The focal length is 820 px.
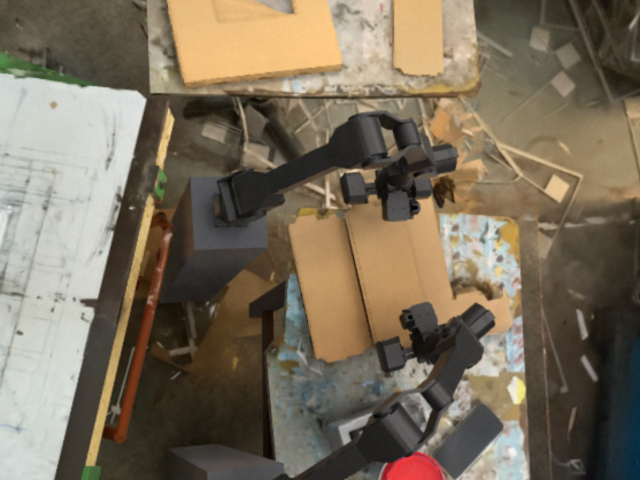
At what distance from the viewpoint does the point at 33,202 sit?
5.009ft

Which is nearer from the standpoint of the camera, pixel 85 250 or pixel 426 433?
pixel 426 433

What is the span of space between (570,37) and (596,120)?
30.8 centimetres

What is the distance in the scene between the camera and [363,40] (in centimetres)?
187.3

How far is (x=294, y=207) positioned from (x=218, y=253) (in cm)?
93.0

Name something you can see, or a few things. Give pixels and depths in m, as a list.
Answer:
- black phone (480, 422): 1.758 m

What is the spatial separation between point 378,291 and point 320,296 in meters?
0.12

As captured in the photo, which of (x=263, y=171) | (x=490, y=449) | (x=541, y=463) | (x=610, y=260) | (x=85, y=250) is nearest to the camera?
(x=263, y=171)

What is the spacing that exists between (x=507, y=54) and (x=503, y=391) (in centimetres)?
141.4

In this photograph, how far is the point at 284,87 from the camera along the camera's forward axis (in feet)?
5.90

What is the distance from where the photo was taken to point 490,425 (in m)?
1.76

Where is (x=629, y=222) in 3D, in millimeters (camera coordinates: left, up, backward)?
(-1052, 61, -2803)

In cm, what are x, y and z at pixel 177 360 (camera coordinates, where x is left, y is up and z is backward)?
(40.2, -33.9, -231.3)

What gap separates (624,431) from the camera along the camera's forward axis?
2.62 m

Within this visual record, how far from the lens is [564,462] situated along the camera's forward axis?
2568mm

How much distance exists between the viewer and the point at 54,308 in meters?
1.48

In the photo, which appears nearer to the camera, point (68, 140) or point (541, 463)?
point (68, 140)

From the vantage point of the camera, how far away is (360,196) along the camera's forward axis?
162.6 cm
